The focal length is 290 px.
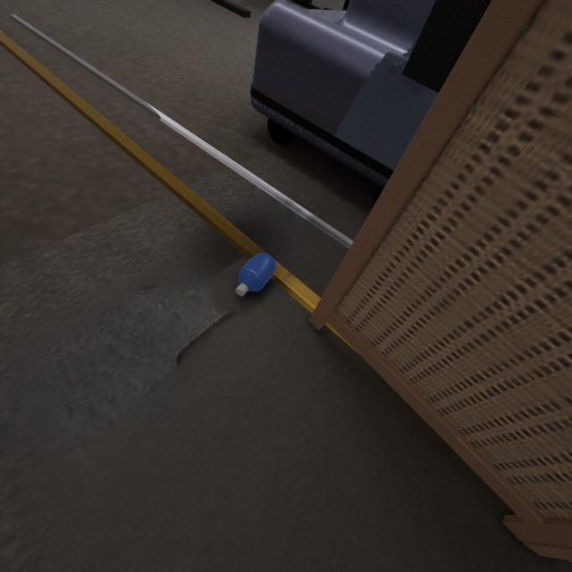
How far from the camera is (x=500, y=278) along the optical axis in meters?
0.33

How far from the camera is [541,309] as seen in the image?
317mm

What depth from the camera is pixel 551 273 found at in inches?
11.63

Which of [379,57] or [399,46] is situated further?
[399,46]

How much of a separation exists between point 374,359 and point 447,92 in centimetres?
41.9

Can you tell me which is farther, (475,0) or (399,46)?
(399,46)

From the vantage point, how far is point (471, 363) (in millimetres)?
409

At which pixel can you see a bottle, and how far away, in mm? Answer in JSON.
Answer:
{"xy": [252, 273], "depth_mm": 612}

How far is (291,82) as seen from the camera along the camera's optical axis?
861mm

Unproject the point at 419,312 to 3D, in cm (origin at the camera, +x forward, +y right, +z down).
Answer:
(43.6, 20.3, 4.0)

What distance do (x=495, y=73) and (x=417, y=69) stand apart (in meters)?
0.48

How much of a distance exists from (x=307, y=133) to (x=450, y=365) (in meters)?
0.80

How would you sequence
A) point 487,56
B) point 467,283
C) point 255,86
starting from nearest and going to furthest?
point 487,56, point 467,283, point 255,86

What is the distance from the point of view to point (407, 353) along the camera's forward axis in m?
0.49

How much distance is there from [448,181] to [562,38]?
0.13 meters

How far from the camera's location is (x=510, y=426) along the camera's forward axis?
0.41 m

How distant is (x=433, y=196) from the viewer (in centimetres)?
34.7

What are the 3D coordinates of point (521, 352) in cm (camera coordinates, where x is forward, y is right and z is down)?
(35.2, 28.9, 8.2)
